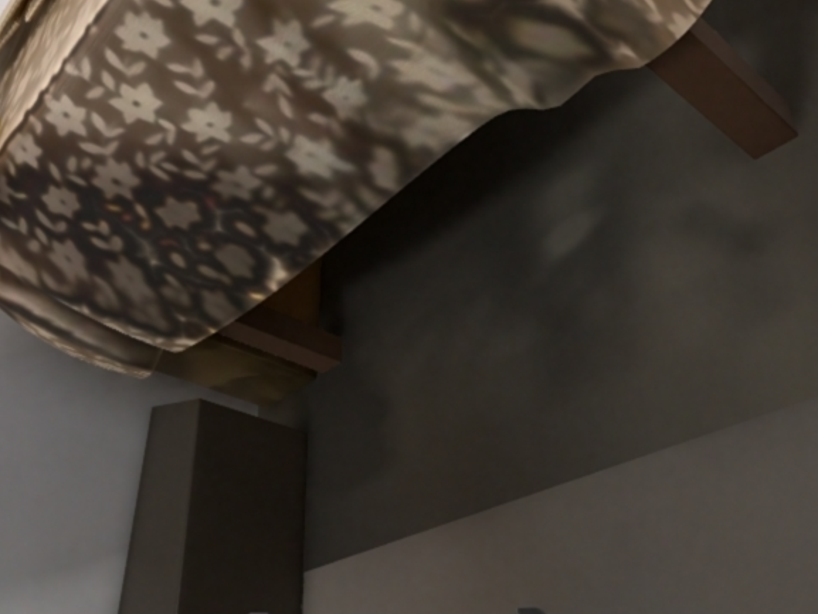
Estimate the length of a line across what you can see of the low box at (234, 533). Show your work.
True span ≈ 19.1 cm
Edges: (133, 521), (303, 542)
Span in the image = sqrt((303 - 133)^2 + (542 - 521)^2) = 171 px
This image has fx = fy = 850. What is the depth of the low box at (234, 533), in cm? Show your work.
Depth = focal length * true span / span in the image = 850 * 19.1 / 171 = 94.9 cm
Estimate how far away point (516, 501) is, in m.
0.736
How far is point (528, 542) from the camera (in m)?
0.712
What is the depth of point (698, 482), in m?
0.611
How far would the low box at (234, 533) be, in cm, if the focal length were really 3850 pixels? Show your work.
Depth = focal length * true span / span in the image = 3850 * 19.1 / 171 = 430.0 cm
